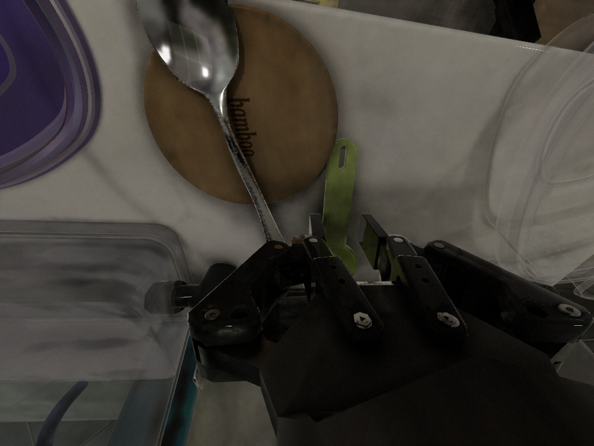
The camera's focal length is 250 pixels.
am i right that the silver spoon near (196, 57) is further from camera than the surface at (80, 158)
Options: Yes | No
No
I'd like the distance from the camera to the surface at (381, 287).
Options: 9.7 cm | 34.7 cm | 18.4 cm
9.7 cm
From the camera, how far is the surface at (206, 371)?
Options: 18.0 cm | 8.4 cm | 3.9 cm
8.4 cm
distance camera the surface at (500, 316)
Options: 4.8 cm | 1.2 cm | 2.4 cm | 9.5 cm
9.5 cm
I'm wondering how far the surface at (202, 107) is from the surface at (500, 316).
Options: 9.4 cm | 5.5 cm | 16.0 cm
16.0 cm
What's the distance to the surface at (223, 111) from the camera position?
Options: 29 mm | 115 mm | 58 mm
115 mm
